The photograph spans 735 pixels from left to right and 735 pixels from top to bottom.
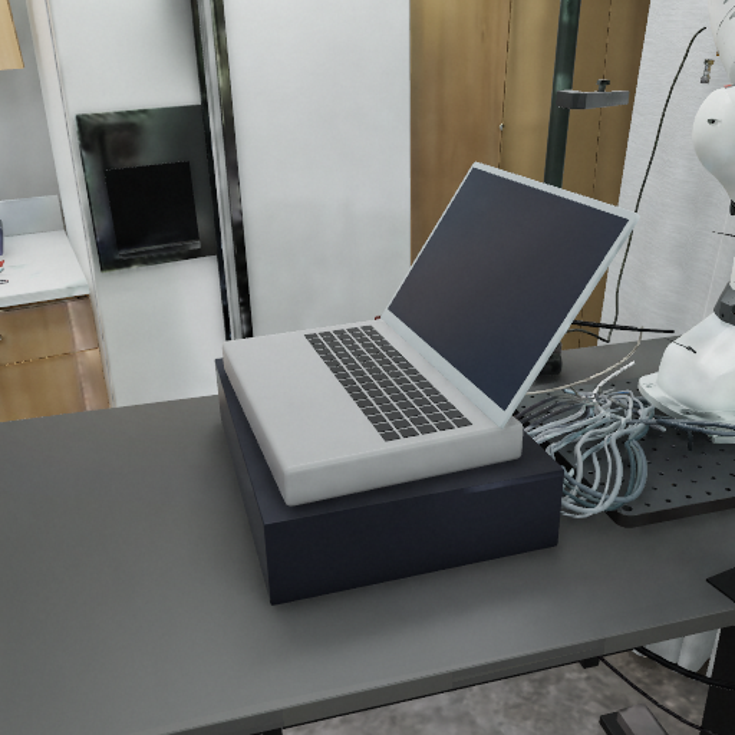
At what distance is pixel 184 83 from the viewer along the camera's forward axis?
1.772m

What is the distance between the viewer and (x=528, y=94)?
91.21 inches

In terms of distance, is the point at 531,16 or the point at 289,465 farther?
the point at 531,16

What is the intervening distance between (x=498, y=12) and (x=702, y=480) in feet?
5.618

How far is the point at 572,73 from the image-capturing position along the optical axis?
1.068 meters

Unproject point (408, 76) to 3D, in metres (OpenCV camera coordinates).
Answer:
(0.104, -0.741, 1.991)

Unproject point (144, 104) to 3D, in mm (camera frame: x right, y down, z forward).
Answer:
(-501, -591, 1752)

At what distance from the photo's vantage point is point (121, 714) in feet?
2.042

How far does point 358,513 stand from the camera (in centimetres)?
72.1

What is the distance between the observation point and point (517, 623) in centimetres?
70.6

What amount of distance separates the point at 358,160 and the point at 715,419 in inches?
51.46

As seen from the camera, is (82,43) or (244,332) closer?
(82,43)

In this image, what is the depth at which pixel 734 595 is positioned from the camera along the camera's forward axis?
0.730 m

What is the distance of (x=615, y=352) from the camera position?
1274 millimetres

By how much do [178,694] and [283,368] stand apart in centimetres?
38.4

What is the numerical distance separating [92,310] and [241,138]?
0.632m

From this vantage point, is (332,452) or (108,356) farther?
(108,356)
